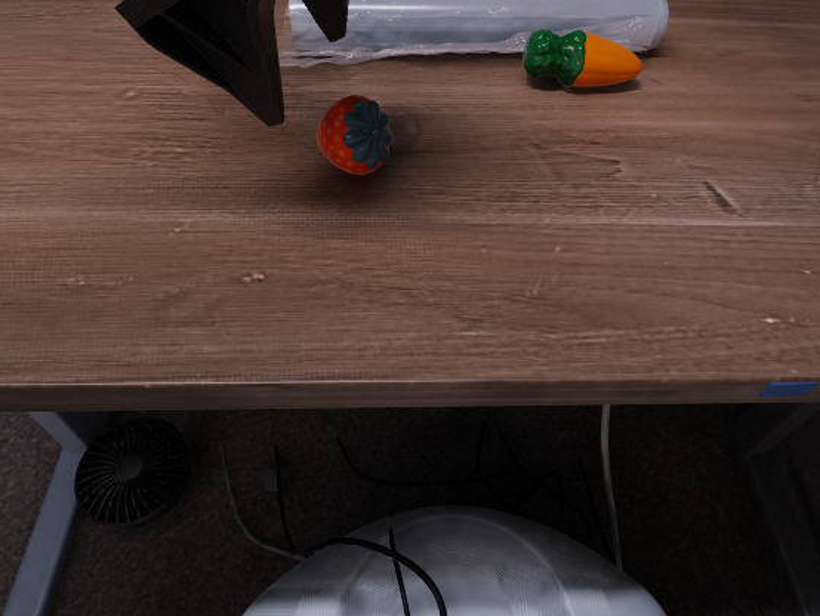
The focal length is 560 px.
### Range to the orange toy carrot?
412 millimeters

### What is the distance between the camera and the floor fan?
1055 millimeters

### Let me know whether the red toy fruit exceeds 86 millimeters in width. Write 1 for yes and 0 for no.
0

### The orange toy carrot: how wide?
39 millimeters

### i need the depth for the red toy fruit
331 millimeters

